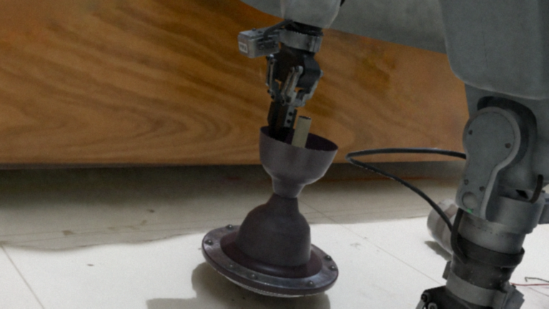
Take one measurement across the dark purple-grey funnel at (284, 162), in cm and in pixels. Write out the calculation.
Real size ≈ 9.2 cm
Edge pixels: (260, 160), (328, 167)
Size in pixels = sqrt((328 - 260)^2 + (167 - 160)^2) = 68 px
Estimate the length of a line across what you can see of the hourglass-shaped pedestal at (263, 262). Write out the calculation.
Real size ≈ 19.1 cm
Edge pixels: (201, 247), (336, 281)
Size in pixels = sqrt((336 - 201)^2 + (281 - 247)^2) = 139 px
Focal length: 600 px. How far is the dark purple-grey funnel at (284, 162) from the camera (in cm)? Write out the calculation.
Distance from the camera = focal length * real size / size in pixels = 600 * 9.2 / 68 = 81.2 cm
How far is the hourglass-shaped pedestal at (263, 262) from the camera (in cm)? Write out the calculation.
Distance from the camera = focal length * real size / size in pixels = 600 * 19.1 / 139 = 82.4 cm
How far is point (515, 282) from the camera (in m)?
1.12
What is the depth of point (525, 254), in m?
1.29
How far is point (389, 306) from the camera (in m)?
0.90
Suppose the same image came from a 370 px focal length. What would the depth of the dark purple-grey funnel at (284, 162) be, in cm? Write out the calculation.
Distance from the camera = focal length * real size / size in pixels = 370 * 9.2 / 68 = 50.1 cm
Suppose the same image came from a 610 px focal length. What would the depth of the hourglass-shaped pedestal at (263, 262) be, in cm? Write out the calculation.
Distance from the camera = focal length * real size / size in pixels = 610 * 19.1 / 139 = 83.8 cm
